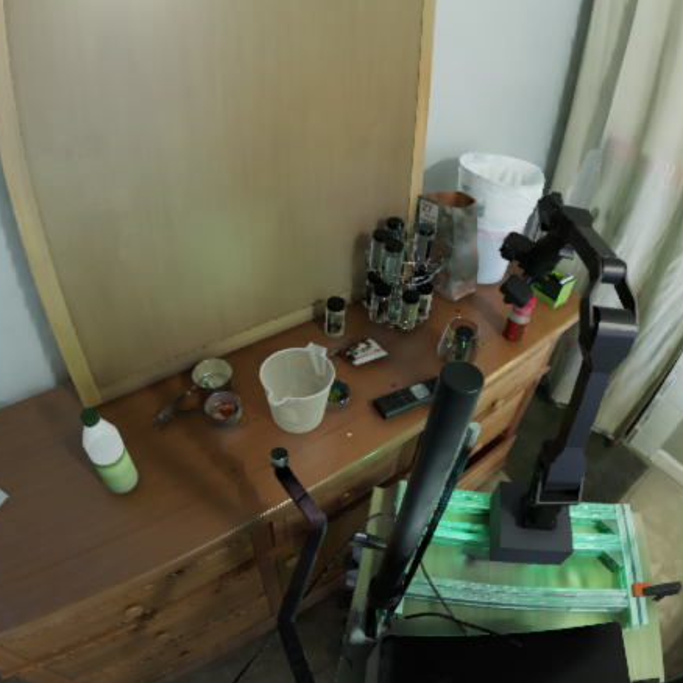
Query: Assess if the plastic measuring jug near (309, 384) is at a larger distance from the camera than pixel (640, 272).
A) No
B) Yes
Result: A) No
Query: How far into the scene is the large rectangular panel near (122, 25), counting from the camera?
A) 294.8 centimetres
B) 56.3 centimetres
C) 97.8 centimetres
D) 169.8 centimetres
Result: B) 56.3 centimetres
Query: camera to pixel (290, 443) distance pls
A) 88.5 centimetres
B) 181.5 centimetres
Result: A) 88.5 centimetres
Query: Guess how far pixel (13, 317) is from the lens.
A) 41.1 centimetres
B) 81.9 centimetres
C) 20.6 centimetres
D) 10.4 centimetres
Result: B) 81.9 centimetres
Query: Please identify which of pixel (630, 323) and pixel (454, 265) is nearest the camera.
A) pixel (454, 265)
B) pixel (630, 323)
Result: B) pixel (630, 323)
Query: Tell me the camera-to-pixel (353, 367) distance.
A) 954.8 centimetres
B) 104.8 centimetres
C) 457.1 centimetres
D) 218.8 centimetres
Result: B) 104.8 centimetres
